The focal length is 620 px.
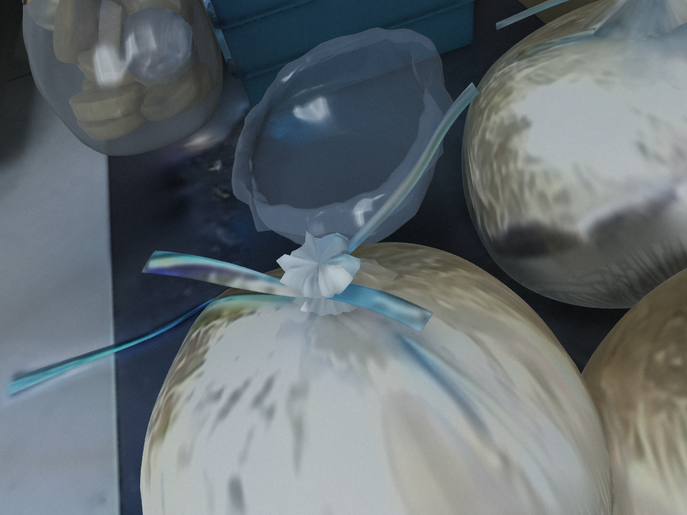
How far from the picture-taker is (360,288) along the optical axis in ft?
0.886

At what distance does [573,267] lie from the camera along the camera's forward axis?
39.5 cm

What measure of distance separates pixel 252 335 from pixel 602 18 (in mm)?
311

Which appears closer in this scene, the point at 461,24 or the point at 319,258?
the point at 319,258

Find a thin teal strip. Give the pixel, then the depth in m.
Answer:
(21, 380), 0.534 m

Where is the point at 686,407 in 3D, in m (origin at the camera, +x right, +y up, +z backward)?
(0.153, -0.067, -0.276)

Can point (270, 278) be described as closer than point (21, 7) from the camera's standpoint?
Yes

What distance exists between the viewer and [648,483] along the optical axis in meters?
0.279

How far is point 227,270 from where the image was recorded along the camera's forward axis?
1.028 ft

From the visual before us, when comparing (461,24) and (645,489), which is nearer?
(645,489)

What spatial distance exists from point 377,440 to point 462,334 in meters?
0.066

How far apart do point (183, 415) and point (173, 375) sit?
32mm

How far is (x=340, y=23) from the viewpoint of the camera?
2.230ft

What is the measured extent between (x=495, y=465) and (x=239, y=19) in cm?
54.2

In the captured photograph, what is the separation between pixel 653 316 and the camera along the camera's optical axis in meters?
0.320

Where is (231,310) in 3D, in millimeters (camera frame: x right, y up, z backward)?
(-57, -27, -314)

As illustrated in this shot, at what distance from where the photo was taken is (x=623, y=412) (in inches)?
11.89

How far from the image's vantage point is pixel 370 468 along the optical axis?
0.238 m
